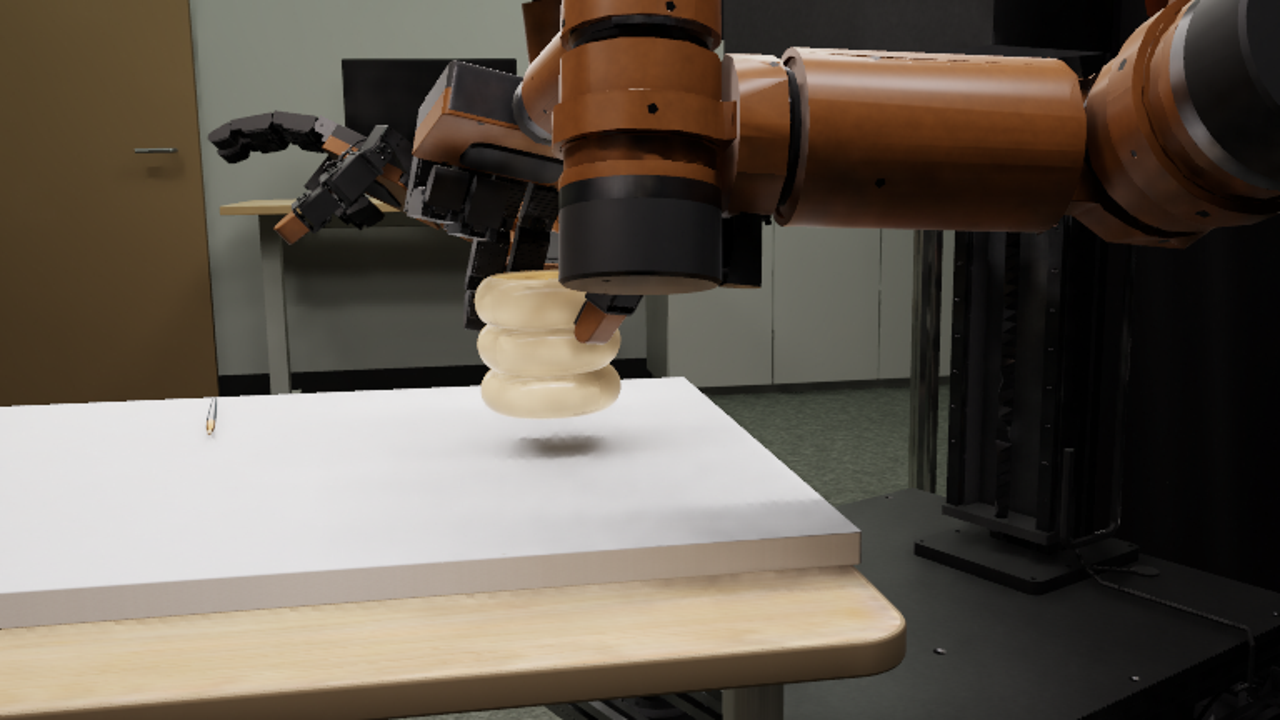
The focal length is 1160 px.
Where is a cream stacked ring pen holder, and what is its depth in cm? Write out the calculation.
Pixel: (527, 345)
Endpoints: (478, 347), (619, 341)
Span in pixels = sqrt((619 - 478)^2 + (347 - 341)^2) = 141 px
Physical span ≈ 10.1 cm
Distance from the camera = focal length * physical span / span in pixels = 1160 * 10.1 / 141 = 83.1 cm
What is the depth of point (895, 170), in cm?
53.4
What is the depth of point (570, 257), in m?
0.53
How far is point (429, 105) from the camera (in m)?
0.75
